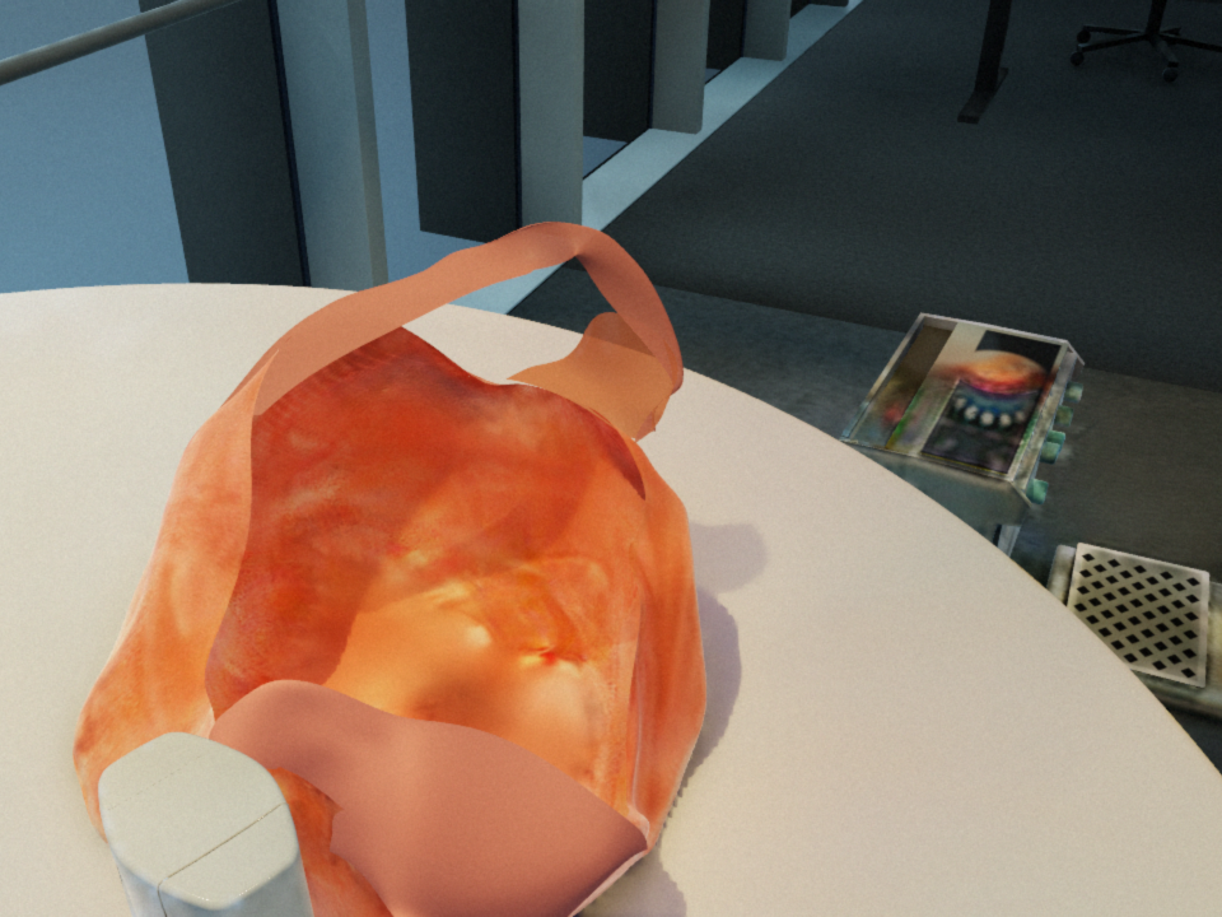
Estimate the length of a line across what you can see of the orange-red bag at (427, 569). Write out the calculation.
Real size ~ 17.7 cm
Opposite edges: (145, 569), (695, 569)
Size in pixels = 695 - 145 = 550 px
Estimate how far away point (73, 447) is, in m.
0.568
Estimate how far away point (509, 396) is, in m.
0.479
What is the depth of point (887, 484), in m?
0.514
